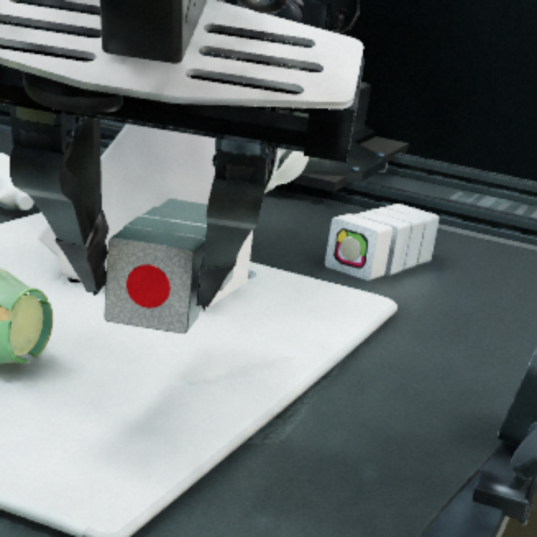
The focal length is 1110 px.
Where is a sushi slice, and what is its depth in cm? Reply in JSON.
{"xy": [169, 286], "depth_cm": 46.1}
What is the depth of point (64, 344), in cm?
55.5
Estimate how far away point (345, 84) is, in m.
0.385
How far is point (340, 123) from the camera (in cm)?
38.5
